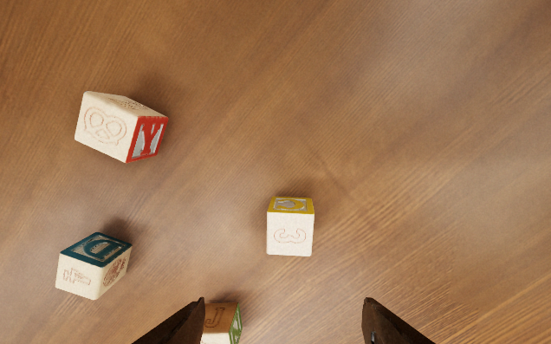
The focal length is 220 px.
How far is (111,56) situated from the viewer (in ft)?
0.505

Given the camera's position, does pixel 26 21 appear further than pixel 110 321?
No

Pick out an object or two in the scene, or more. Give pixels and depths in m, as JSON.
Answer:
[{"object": "white cube", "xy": [292, 226], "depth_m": 0.135}]

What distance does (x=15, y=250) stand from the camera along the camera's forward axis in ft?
0.646

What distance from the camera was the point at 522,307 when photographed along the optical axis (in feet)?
0.537

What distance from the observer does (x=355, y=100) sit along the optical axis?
14.3cm

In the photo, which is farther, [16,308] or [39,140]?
[16,308]

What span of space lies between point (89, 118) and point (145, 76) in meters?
0.044

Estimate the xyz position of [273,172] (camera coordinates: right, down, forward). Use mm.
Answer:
(0, 1, 160)

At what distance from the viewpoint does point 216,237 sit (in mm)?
176

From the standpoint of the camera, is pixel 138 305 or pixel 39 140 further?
pixel 138 305

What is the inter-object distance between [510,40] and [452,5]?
0.042m

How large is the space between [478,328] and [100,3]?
37.3 centimetres

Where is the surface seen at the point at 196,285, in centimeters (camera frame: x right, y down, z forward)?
(-6.6, 9.8, 18.9)

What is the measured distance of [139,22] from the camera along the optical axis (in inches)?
5.81

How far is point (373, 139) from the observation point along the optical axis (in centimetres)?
14.8

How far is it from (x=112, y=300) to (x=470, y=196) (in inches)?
12.09

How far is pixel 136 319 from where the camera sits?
203 millimetres
